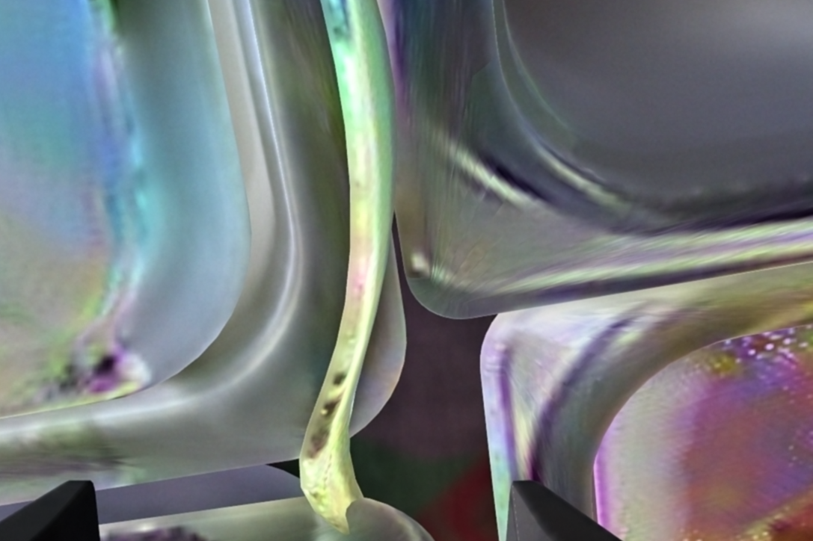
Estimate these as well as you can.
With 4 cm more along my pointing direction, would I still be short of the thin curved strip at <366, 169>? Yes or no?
Yes
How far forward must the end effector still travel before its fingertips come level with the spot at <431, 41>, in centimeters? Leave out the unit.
7.2
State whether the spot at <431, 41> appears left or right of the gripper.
right
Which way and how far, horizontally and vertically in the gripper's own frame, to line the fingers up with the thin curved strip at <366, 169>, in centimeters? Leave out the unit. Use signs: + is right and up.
[0.8, 2.2]
